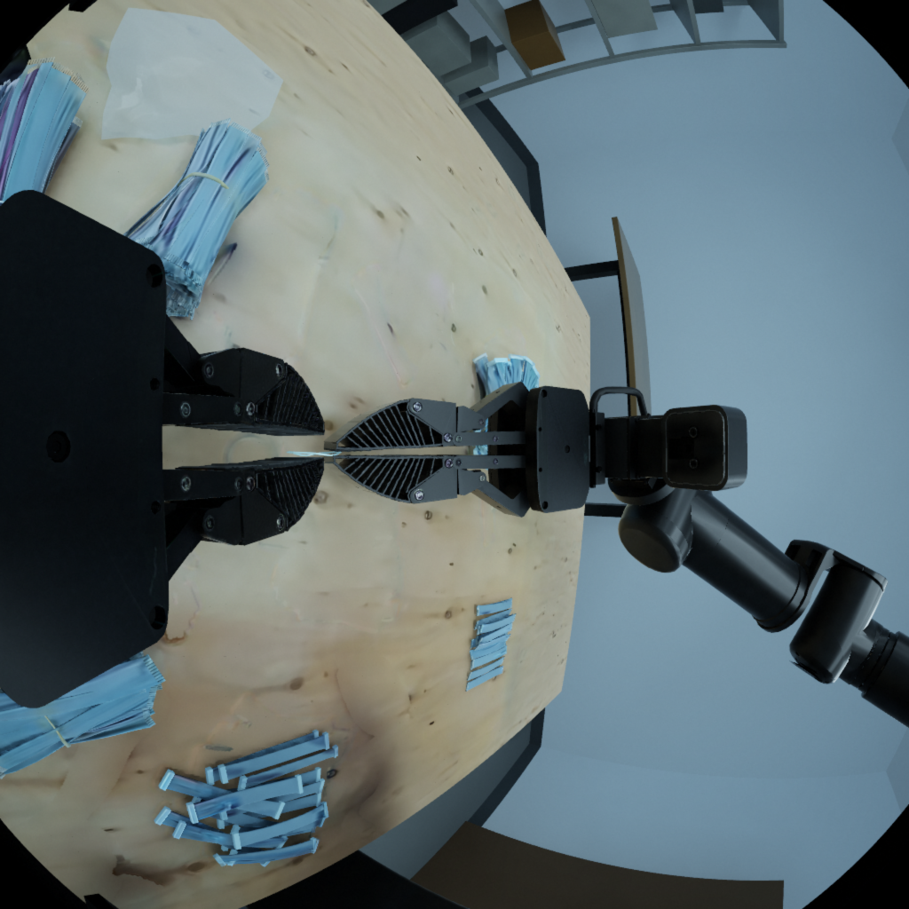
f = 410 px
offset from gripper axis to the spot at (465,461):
Right 76 millimetres and down 9 millimetres.
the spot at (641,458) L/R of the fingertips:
Right.
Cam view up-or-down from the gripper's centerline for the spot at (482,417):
Up.
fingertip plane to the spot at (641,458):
85 millimetres.
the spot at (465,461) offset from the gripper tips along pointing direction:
54 millimetres.
